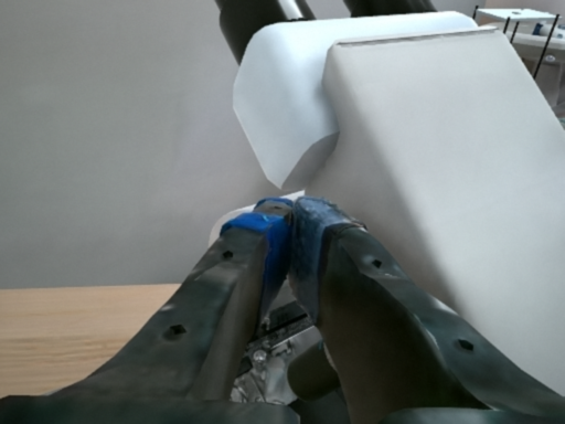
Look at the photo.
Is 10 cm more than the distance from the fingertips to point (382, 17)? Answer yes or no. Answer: yes
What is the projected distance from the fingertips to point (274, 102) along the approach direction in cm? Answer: 2.1 cm
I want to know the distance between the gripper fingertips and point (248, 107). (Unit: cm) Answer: 3.9 cm
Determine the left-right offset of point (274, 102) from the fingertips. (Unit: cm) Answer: left 0.4 cm
